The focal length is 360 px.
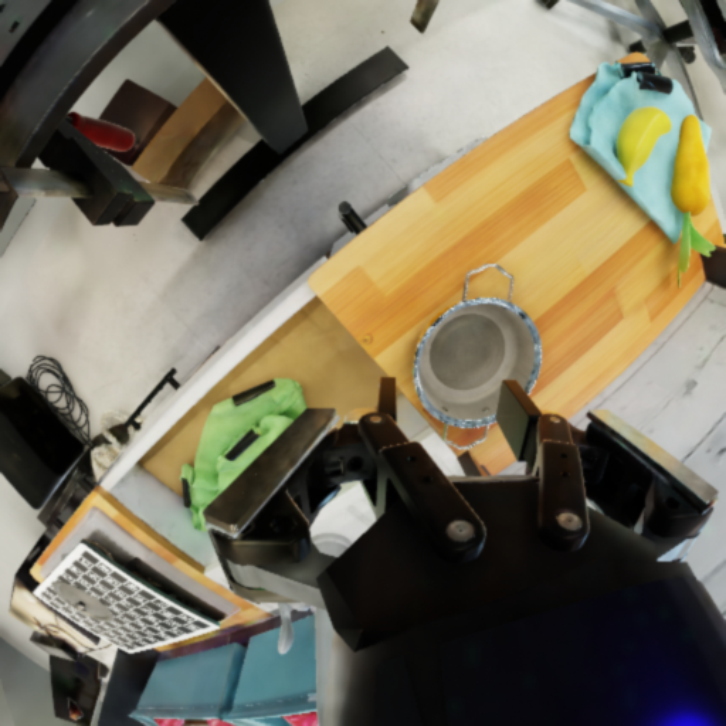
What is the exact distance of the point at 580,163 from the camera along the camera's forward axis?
0.727 feet

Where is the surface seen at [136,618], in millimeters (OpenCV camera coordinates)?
(-306, 347, 338)

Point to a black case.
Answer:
(31, 431)

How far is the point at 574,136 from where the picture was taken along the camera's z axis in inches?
8.15

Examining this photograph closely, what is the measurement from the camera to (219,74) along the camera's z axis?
0.827 ft

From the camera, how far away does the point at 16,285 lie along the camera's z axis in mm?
716

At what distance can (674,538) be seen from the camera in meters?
0.07

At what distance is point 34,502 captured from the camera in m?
0.81

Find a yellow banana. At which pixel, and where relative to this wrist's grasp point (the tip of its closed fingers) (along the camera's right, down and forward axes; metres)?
[641, 131], offset (0.172, -0.190, 0.011)

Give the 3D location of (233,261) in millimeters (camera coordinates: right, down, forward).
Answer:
(-296, -231, 773)

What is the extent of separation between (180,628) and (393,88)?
1.06 metres

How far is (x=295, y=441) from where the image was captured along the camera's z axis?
0.330ft

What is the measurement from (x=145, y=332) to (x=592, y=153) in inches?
37.47

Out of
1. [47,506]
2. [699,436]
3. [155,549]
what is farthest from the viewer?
[47,506]

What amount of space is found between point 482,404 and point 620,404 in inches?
5.42

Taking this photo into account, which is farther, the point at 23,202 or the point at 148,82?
the point at 23,202

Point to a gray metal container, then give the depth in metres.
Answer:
[451, 360], 0.273 metres

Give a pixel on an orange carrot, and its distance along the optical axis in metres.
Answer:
(688, 152), 0.187 metres

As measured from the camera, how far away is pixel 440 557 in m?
0.07

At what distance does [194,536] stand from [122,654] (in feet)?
1.21

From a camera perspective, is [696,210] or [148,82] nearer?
[696,210]
